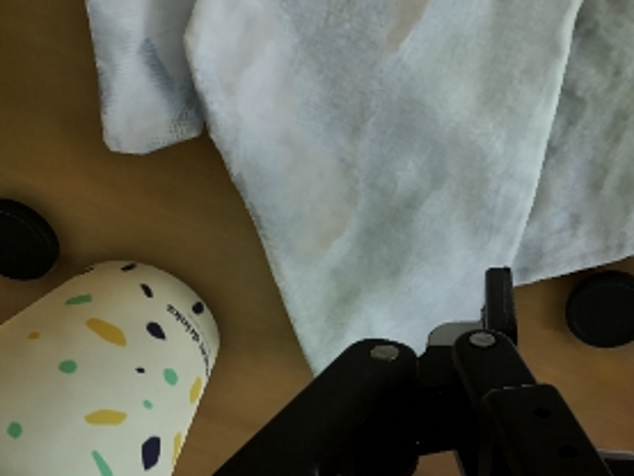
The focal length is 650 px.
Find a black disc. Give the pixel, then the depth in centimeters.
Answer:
(28,257), 27.0 centimeters

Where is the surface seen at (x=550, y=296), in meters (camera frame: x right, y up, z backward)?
(0.088, -0.021, -0.225)

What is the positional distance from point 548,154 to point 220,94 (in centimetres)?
9.7

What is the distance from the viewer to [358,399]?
0.342 feet

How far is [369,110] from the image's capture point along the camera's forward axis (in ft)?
0.61

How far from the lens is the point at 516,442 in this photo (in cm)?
8.3

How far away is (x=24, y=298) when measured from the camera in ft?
0.94

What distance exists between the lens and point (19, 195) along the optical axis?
265 mm

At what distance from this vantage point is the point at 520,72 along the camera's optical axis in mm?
172

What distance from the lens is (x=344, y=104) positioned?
0.617 feet

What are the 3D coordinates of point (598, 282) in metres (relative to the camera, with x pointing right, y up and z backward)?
(0.101, -0.015, -0.211)

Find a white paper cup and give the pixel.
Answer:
(83,406)

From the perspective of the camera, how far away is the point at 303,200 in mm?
208
